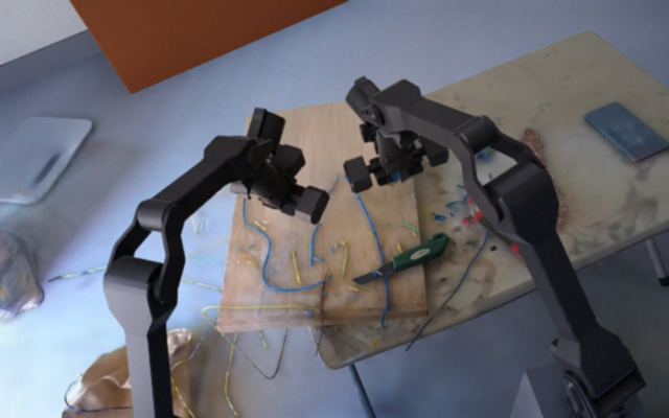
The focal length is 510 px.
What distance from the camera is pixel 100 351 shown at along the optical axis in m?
1.501

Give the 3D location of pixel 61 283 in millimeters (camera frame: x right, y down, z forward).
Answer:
(-910, 249, 1684)

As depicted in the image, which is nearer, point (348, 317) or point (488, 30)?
point (348, 317)

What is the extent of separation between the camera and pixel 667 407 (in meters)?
1.139

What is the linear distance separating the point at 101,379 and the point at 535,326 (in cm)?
112.9

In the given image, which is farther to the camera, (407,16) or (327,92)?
(407,16)

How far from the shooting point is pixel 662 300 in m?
1.282

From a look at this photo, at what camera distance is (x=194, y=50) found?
7.320 ft

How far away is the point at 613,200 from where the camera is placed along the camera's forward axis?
3.184 ft

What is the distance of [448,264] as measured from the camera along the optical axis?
0.954m

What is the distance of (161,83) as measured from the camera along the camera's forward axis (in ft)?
7.424

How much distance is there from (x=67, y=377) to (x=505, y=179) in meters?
1.416

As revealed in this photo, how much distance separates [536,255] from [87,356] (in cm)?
137.8

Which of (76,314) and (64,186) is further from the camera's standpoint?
(64,186)

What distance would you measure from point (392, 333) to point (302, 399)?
1.720 feet

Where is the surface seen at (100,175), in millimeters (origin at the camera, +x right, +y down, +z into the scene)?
(-910, -132, 1971)

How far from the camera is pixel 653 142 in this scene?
101.9cm
